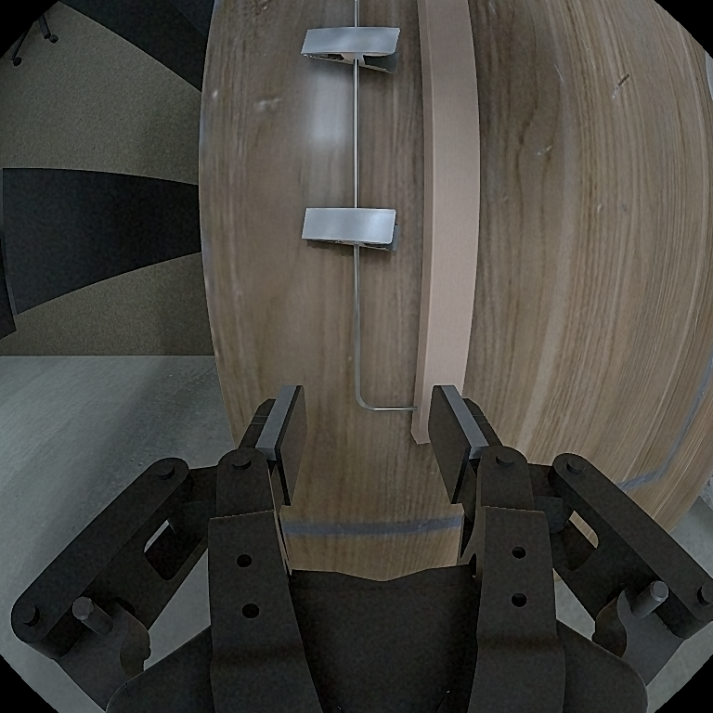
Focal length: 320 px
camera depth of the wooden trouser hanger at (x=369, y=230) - 0.138 meters.
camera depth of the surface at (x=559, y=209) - 0.152 meters.
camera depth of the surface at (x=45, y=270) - 0.204 meters.
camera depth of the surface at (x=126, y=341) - 1.105 meters.
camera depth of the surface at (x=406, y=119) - 0.136 meters.
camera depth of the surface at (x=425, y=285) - 0.163 meters.
